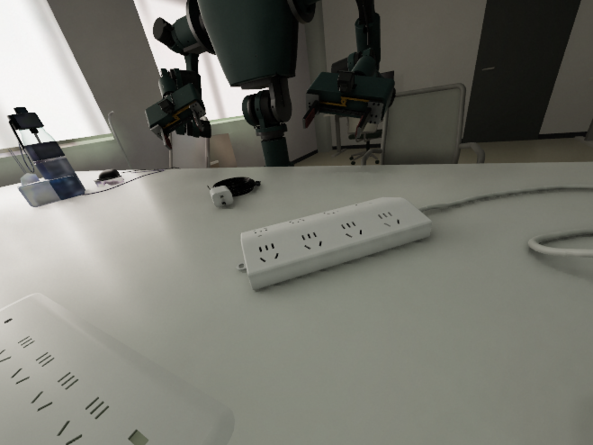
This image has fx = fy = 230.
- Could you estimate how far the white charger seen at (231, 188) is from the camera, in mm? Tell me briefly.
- Looks like 507 millimetres.
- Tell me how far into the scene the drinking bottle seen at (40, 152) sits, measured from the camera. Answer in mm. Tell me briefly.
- 717 millimetres from the camera.
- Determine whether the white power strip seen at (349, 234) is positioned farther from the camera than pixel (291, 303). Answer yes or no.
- yes
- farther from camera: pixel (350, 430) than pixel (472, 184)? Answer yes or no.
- no
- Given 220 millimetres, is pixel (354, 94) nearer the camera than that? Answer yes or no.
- no
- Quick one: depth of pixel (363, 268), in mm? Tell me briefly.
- Estimated at 228 millimetres.
